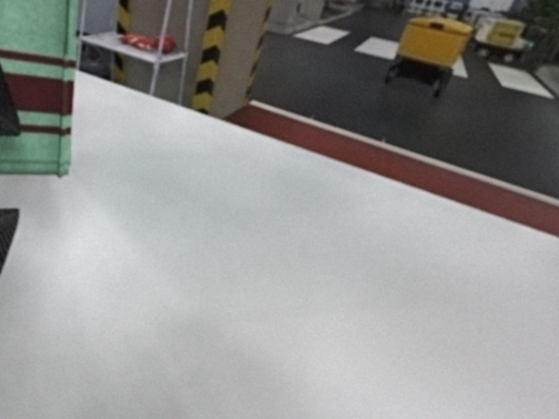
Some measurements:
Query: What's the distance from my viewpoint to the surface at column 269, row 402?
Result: 249 millimeters
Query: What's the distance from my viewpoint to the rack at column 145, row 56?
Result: 1877 millimeters
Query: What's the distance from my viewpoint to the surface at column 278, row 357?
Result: 275 millimeters
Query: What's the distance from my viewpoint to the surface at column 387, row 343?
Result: 318 millimeters
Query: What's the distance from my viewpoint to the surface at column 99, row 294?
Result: 261 millimeters
